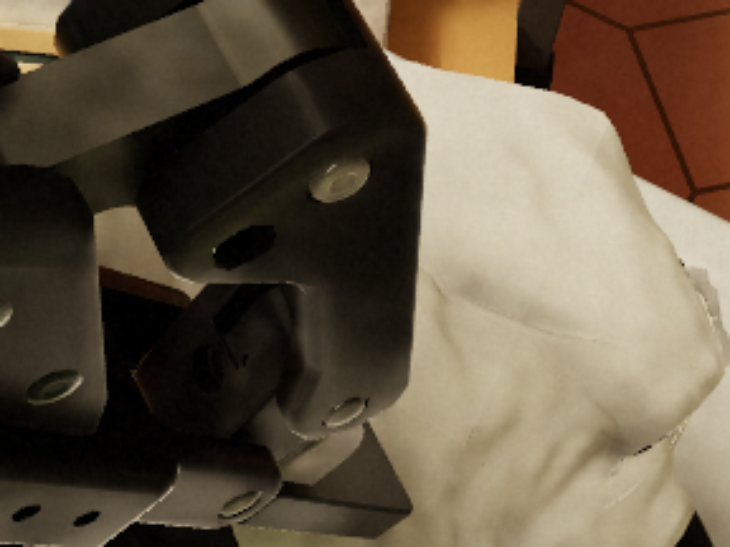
**What's the range from the camera to the surface at x=477, y=115? Reply in plain English.**
The camera is 300 millimetres from the surface at x=477, y=115.

**Is the surface at x=249, y=178 less than 90 millimetres out from the lens?**
Nope

**Find the distance between the surface at x=176, y=94 and the camera. Reply in plain English.**
Somewhere near 143 millimetres.

**Who's closer to the camera, the surface at x=277, y=307 or the surface at x=528, y=289? Reply in plain English.**
The surface at x=277, y=307, I think.

**Say the depth of the surface at x=589, y=376. Reply in plain English.**
The camera is 277 millimetres from the surface at x=589, y=376.

**Work out how far the surface at x=528, y=289 is from the surface at x=249, y=178. Reply in plain English.**
The distance is about 145 millimetres.

**Depth estimate for the surface at x=480, y=231, please. Reply in plain English.**
287 millimetres.

